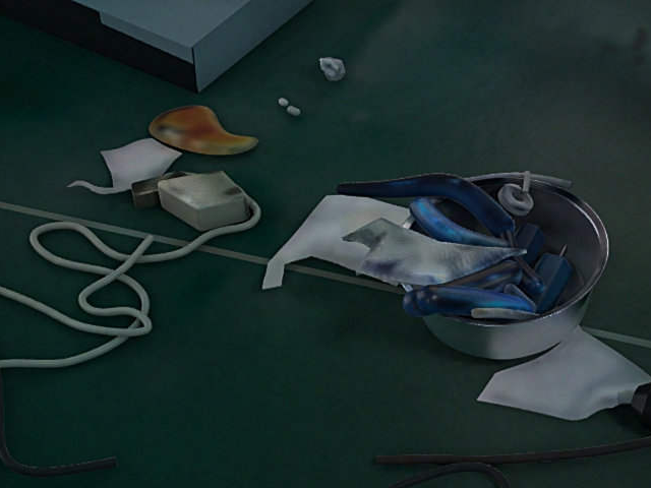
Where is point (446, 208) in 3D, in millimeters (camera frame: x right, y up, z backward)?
(82, 24, -1373)

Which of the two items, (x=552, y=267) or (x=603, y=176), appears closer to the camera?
(x=552, y=267)

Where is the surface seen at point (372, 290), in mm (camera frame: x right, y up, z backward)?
(33, -32, -1397)

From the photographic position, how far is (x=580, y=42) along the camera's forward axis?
1.57 m

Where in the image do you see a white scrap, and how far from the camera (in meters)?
(131, 166), 1.516 meters

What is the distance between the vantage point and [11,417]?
1345 millimetres

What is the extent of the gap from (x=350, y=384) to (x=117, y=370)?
160 millimetres

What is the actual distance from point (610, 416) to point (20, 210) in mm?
476

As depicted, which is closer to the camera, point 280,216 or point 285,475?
point 285,475

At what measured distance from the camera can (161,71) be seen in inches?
62.45

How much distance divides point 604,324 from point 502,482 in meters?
0.16

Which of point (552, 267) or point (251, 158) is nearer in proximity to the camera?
point (552, 267)

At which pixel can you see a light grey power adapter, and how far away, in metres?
(212,199), 1.447 metres

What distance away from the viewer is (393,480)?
4.169 feet

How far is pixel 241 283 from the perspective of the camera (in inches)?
55.72

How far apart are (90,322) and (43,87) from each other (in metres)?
0.27

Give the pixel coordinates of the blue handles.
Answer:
(409, 189)

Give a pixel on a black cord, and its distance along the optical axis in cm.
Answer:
[57,473], 129.4 cm

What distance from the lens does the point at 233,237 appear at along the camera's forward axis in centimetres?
145.1

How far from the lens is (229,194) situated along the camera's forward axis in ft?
4.75

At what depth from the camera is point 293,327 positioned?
1378mm
